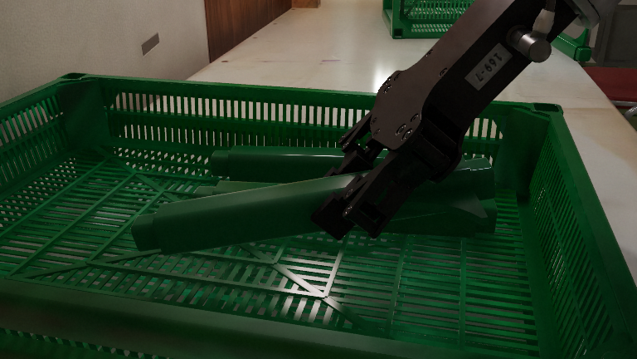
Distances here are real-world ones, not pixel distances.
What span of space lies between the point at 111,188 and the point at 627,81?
1867 millimetres

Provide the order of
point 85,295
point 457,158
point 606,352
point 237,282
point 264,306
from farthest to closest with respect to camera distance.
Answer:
point 264,306 → point 237,282 → point 457,158 → point 85,295 → point 606,352

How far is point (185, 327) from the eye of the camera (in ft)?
0.653

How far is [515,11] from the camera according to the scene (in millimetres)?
236

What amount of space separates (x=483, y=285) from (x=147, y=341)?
7.22 inches

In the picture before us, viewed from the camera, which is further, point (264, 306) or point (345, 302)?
point (264, 306)

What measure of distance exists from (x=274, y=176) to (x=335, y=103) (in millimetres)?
77

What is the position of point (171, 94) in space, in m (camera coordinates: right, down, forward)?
(-0.124, -0.072, 0.483)

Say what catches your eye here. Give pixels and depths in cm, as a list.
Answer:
- green tapered block [219,217]: 29.0 cm

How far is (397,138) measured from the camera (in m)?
0.246

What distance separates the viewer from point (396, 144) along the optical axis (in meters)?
0.242

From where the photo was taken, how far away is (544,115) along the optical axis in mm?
394

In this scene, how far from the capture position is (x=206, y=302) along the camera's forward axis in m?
0.344

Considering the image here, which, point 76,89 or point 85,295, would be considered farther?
point 76,89

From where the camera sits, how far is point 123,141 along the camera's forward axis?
49.4cm

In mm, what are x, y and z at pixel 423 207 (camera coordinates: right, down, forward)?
(52, 14, 281)

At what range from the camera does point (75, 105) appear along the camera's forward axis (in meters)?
0.476

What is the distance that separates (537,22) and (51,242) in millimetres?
295
